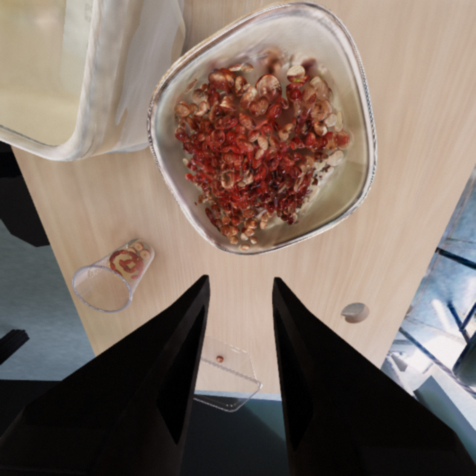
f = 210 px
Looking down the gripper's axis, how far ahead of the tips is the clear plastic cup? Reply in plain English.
I'd say 5.1 in.
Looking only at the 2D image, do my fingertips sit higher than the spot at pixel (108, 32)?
No.
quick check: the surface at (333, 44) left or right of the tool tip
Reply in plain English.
That's right.
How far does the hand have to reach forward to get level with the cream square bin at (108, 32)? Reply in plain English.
I'd say 2.6 in.
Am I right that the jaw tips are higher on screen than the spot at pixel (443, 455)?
Yes.
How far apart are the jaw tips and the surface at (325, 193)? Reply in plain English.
It measures 5.0 in.
